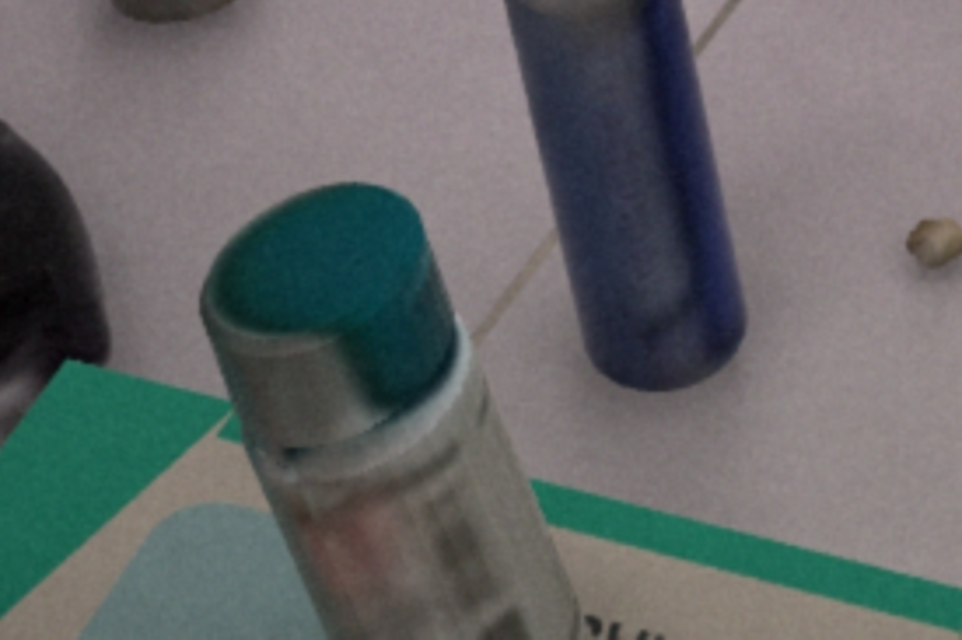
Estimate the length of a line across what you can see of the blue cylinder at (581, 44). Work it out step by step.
Physical span: about 3.7 cm
Edge pixels: (518, 59), (685, 21)
Span in the image = sqrt((685 - 518)^2 + (59 - 21)^2) = 171 px
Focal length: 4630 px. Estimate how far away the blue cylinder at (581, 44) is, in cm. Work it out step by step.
Depth = focal length * physical span / span in the image = 4630 * 3.7 / 171 = 100.2 cm
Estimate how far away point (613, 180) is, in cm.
101.4
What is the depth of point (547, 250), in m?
1.100
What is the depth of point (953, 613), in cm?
73.1
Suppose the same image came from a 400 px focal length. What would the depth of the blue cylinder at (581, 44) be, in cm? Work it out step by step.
Depth = focal length * physical span / span in the image = 400 * 3.7 / 171 = 8.7 cm
